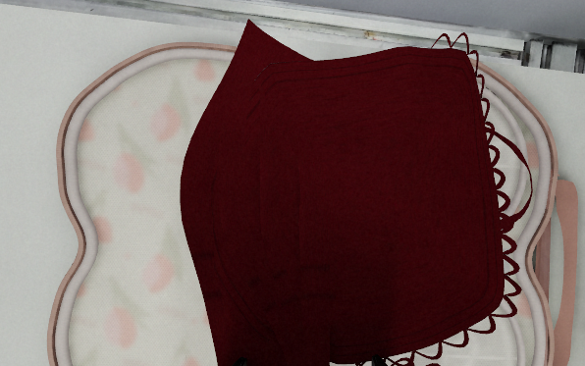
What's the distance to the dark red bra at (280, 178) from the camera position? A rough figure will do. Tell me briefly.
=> Maybe 15 cm.
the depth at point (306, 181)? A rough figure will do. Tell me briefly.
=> About 15 cm.
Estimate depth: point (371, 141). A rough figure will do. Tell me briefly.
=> Looks like 15 cm.
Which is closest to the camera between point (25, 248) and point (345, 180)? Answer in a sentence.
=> Point (345, 180) is closest.
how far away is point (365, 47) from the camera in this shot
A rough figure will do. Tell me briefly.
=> Approximately 33 cm.
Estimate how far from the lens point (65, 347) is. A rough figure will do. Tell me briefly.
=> 30 cm from the camera.
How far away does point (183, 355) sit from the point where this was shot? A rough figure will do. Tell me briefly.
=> Depth: 31 cm.
